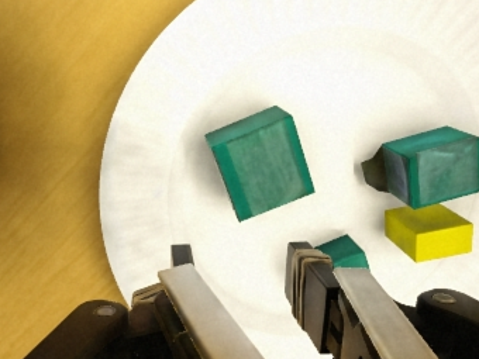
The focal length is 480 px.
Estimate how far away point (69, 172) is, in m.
0.241
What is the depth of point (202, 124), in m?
0.232
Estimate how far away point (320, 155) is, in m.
0.243
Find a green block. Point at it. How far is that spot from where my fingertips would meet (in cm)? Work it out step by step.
Where the fingertips would meet: pixel (238, 268), depth ~ 17.4 cm
Green block: pixel (437, 155), depth ~ 21.6 cm
Forward = object depth - fingertip depth = 21.6 - 17.4 = 4.2 cm
Right of the fingertips ~ 9.5 cm
Down from the fingertips ~ -4.6 cm
Distance = sqrt(forward**2 + right**2 + down**2) = sqrt(4.2**2 + 9.5**2 + (-4.6)**2) = 11.4 cm
